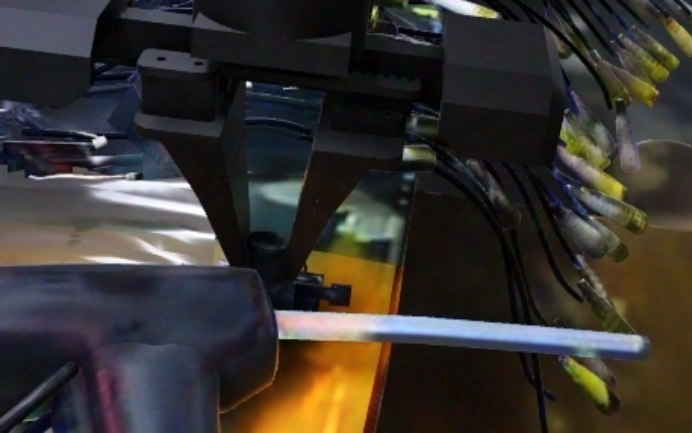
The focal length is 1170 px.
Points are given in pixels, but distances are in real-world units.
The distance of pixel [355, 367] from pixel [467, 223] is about 59.6cm.
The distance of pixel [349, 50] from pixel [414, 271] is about 68.6cm.
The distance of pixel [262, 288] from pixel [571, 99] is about 43.3cm.
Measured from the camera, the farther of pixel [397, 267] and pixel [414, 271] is pixel [414, 271].
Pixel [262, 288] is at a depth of 40.0cm.
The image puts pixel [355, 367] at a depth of 42.2cm.
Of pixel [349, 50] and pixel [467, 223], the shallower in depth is pixel [349, 50].
